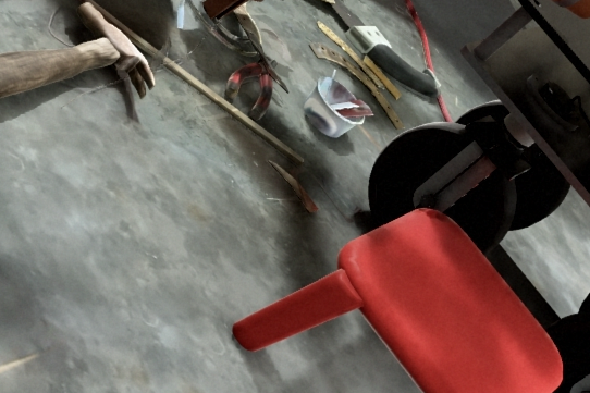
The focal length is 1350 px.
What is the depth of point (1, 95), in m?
1.388
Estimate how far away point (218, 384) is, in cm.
136.8
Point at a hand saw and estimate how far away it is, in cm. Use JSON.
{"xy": [420, 82], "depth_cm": 216.4}
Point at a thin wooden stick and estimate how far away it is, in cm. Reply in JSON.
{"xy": [240, 114], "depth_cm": 174.7}
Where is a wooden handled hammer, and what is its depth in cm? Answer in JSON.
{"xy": [5, 76], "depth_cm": 139.9}
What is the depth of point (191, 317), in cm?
141.2
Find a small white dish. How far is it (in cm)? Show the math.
Location: (337, 126)
Edge pixels: (316, 86), (347, 130)
Span in the image = sqrt((347 - 316)^2 + (130 - 86)^2) = 54 px
True span ≈ 7.5 cm
Depth = focal length * true span / span in the image = 1350 * 7.5 / 54 = 187.5 cm
